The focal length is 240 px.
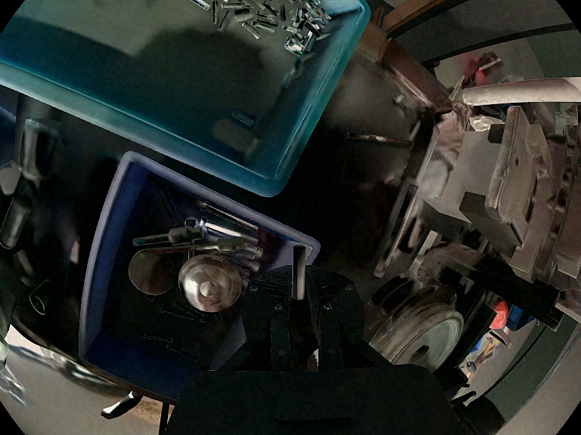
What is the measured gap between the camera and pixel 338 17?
0.204m

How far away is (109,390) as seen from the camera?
35.96 inches

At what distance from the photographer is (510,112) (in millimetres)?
156

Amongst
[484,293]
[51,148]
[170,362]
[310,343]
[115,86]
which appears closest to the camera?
[115,86]

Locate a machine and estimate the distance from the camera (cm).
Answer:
[554,216], 15.8 cm

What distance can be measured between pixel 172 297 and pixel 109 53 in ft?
0.909

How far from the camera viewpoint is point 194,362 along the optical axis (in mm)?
294

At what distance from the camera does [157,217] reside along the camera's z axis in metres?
0.238

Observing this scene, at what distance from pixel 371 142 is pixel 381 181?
0.056 m

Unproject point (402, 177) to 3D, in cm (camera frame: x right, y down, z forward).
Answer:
(16.2, -5.8, 31.3)

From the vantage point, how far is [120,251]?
23.2cm

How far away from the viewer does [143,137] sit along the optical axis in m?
0.124

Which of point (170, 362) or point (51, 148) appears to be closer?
point (51, 148)

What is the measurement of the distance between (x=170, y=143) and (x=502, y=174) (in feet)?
0.922

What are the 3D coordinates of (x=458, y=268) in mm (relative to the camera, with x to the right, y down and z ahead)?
(271, 82, 308)

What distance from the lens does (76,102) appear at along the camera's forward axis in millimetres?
91

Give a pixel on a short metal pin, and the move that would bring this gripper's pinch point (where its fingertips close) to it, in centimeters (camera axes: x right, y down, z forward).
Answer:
(299, 261), offset (0.1, -0.9, -1.0)

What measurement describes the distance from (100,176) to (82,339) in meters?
0.202

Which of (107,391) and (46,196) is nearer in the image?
(46,196)
